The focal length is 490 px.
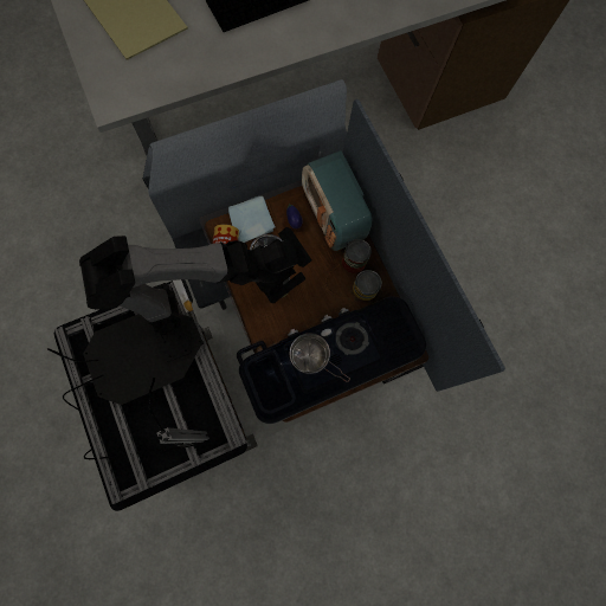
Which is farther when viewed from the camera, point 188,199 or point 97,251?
point 188,199

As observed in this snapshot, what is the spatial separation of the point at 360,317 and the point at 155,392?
561mm

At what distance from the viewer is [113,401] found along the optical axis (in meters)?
1.192

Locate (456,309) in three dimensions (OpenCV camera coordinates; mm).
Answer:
(325, 14, 1041)

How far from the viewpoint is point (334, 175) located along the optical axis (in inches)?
49.06

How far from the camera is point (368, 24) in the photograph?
1514mm

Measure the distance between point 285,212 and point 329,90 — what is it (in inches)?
13.89

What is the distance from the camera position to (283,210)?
1.369 m

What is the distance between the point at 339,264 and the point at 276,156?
0.354 m

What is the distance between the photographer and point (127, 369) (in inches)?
47.87

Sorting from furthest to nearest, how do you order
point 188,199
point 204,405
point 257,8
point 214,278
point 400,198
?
1. point 257,8
2. point 188,199
3. point 204,405
4. point 400,198
5. point 214,278

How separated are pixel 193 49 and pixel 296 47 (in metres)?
0.308

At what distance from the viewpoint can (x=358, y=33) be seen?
150.3cm

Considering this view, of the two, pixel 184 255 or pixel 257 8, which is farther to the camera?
pixel 257 8

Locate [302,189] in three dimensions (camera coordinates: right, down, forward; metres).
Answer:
(-0.002, -0.320, 1.388)

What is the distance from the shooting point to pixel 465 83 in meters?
2.043

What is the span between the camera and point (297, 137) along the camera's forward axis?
1356 millimetres

